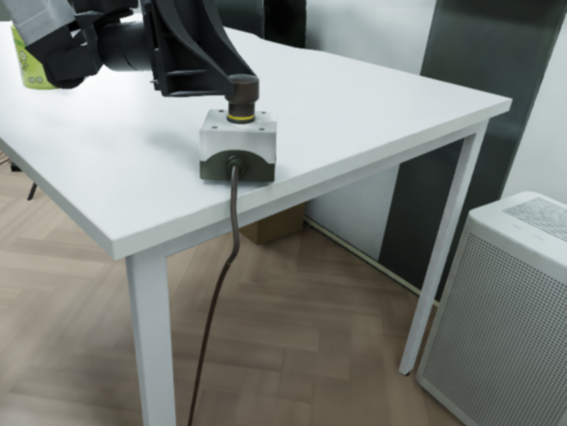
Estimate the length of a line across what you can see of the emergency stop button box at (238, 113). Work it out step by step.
Real span ~ 9.6 cm
Edges: (237, 166), (239, 74)
Span in pixels = sqrt((239 - 237)**2 + (166 - 74)**2) = 92 px
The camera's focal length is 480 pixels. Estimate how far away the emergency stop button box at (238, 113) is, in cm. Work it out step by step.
Depth = focal length * real span / span in pixels = 480 * 9.6 / 92 = 50.1 cm
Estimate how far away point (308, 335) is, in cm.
136.8
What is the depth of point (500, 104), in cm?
86.3
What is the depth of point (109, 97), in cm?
79.1
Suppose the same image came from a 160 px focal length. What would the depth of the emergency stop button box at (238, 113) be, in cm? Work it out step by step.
Depth = focal length * real span / span in pixels = 160 * 9.6 / 92 = 16.7 cm
